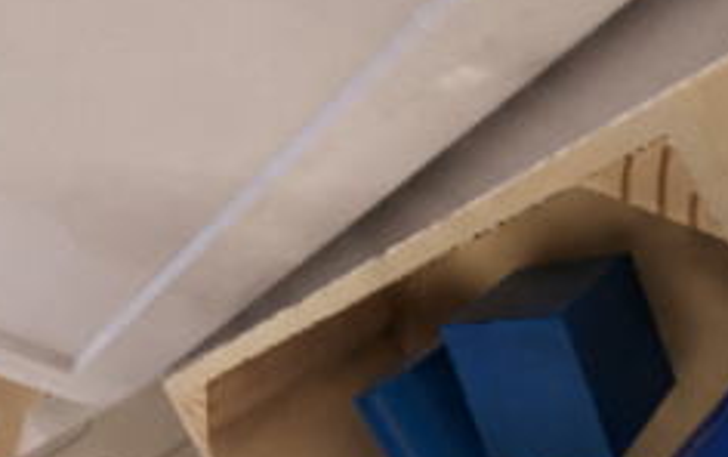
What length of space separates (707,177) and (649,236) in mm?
74

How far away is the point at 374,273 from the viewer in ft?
0.388

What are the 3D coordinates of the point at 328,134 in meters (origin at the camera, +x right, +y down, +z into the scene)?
(-0.007, -0.020, 0.169)

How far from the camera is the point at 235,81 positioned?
0.555 ft

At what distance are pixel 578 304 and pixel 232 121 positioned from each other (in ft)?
0.284

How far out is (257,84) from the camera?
0.169 meters

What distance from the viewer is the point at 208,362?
0.522 feet

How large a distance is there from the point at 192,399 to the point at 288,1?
3.20 inches

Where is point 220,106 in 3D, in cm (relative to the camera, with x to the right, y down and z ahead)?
(-3.1, -2.7, 17.7)

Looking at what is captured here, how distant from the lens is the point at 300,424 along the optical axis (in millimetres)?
185

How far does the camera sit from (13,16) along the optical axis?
0.167m

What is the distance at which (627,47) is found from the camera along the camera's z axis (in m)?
0.143

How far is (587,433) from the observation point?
14.0cm

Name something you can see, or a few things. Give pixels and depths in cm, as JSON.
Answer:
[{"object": "blue cube", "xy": [550, 402], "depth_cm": 14.3}]
